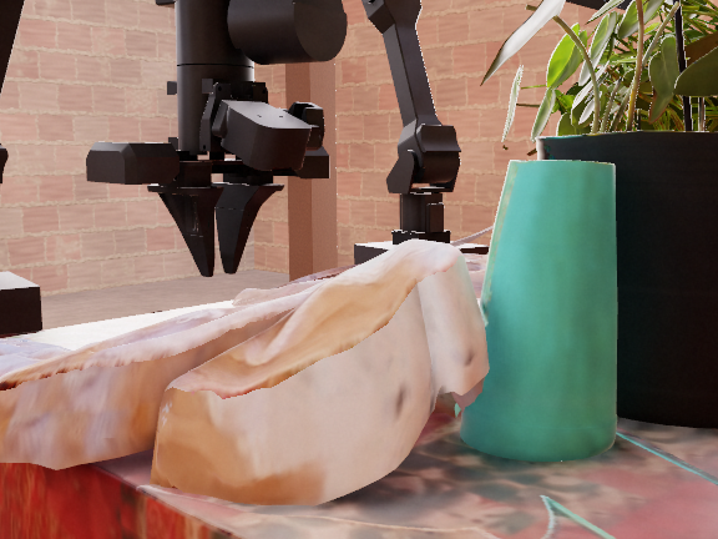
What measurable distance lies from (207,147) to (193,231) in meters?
0.07

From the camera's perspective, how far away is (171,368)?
38.2 centimetres

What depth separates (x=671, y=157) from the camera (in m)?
0.38

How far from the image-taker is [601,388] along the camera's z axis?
14.60 inches

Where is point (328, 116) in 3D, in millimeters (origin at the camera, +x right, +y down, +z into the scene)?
(-85, -424, 2394)

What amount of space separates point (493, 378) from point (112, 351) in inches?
6.76

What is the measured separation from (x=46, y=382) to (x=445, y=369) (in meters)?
0.18

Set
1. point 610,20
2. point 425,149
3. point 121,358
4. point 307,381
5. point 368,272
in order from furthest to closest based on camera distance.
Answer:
1. point 425,149
2. point 610,20
3. point 368,272
4. point 121,358
5. point 307,381

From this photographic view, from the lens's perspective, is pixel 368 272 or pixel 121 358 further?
pixel 368 272

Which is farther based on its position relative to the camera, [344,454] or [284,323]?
[284,323]

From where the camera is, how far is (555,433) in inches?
14.31

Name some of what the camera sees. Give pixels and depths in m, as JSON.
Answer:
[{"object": "stained white cloth", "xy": [244, 373], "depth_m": 0.373}]

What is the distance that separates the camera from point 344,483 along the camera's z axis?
1.064 ft

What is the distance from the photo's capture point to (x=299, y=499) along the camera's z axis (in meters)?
0.32

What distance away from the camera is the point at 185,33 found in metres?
0.62

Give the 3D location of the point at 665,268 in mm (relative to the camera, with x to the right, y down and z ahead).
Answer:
(142, 0, 396)

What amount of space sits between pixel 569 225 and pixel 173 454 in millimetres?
189

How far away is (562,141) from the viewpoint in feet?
1.40
